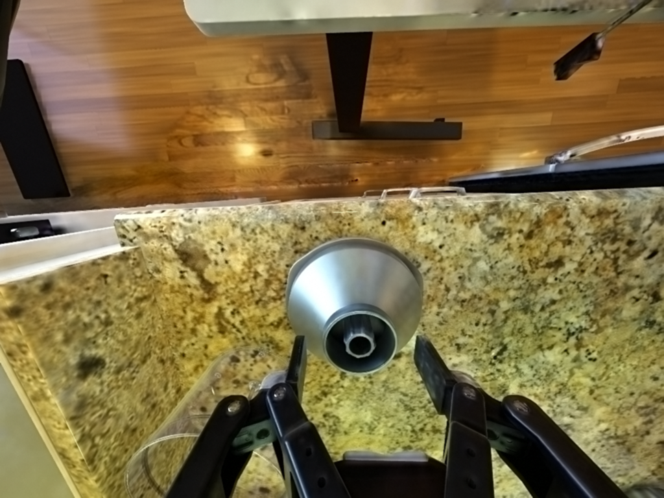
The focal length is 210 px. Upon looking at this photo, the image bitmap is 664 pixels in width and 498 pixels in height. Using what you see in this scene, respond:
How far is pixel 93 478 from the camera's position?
0.583ft

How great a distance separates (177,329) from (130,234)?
0.120m

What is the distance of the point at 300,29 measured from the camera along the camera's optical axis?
0.794 feet

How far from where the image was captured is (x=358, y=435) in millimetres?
296

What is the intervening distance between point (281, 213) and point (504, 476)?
19.34 inches

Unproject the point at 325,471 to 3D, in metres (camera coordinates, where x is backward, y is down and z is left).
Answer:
(-0.066, 0.069, 0.002)

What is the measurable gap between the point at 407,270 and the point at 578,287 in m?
0.211

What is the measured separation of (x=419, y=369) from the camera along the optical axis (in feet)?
0.443

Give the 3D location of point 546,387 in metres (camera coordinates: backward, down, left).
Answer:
(-0.270, 0.176, -0.272)

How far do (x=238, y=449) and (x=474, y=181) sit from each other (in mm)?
1004

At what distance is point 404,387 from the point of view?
0.273 metres

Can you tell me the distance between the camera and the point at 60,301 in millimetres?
161

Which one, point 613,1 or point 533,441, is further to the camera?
point 613,1

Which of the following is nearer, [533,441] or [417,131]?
[533,441]

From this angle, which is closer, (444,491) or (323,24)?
(444,491)

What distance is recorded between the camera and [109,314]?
194mm

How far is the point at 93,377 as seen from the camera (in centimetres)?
18.0

